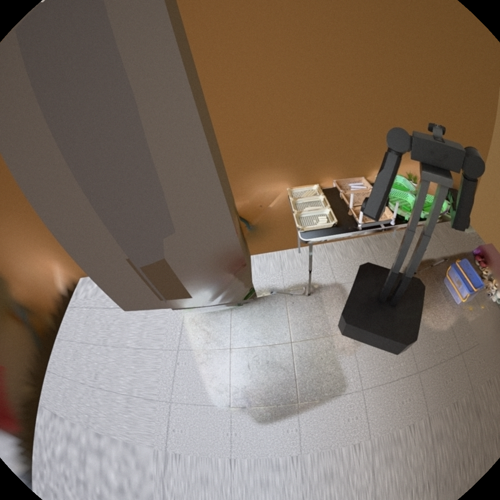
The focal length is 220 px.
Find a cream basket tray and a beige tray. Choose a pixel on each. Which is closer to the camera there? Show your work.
Cream basket tray: at (302, 220), depth ≈ 152.0 cm
Beige tray: at (341, 184), depth ≈ 173.6 cm
Compare the depths: 152.0 < 173.6
Closer to the camera: cream basket tray
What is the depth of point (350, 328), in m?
1.400
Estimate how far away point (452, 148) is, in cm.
61.1
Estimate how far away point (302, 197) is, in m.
1.650
